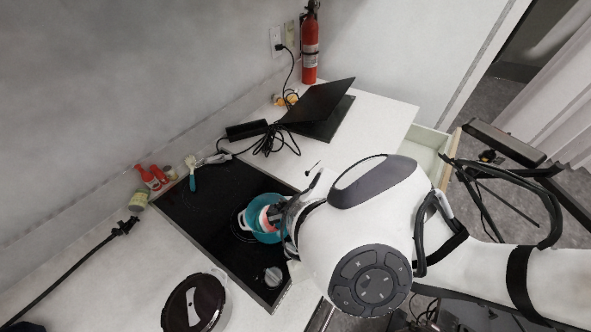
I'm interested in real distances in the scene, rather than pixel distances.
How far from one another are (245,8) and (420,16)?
25.88 inches

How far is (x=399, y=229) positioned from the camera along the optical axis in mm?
179

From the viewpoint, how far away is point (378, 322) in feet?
3.610

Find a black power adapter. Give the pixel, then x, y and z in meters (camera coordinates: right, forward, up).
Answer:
(248, 131), at (-0.188, 0.801, 0.136)

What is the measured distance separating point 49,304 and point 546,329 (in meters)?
1.195

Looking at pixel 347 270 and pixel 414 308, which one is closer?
pixel 347 270

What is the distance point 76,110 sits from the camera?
45.8 cm

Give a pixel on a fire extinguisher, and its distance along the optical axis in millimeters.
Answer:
(310, 58), 989 millimeters

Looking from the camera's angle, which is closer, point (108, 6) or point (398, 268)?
point (398, 268)

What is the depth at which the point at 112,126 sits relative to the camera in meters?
0.524

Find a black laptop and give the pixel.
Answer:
(328,107)

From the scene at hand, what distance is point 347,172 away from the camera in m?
0.257

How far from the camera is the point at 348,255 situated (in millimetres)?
159

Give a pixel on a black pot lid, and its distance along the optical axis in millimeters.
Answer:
(202, 301), 369 millimeters

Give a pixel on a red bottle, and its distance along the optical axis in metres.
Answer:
(151, 179), 0.616 metres

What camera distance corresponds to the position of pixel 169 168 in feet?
2.140

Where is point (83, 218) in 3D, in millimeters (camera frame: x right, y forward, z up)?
(-572, 537, -144)

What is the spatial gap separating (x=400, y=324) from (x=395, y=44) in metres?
1.360

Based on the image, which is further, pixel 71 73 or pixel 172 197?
pixel 172 197

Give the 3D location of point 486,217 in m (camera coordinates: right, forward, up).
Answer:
(0.248, 0.261, -0.067)

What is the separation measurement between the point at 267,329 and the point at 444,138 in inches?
39.28

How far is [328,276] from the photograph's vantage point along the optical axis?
0.538ft
